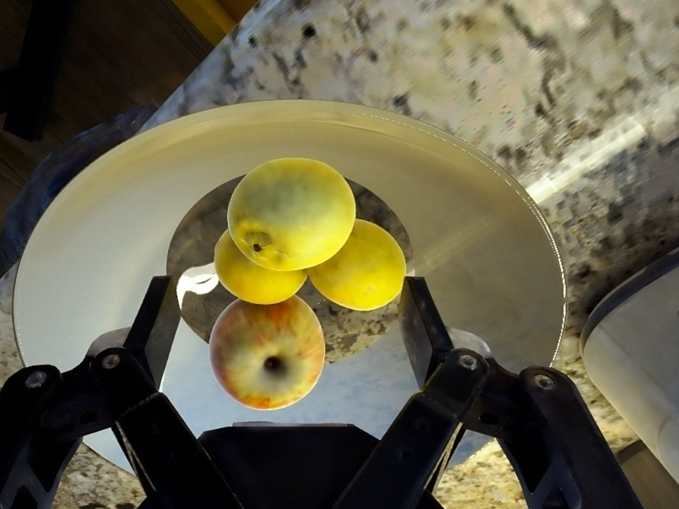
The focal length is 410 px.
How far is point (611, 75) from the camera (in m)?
0.245
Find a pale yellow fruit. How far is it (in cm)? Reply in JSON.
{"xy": [280, 194], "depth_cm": 19.7}
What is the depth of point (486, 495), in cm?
48.4
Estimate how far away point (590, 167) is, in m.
0.274
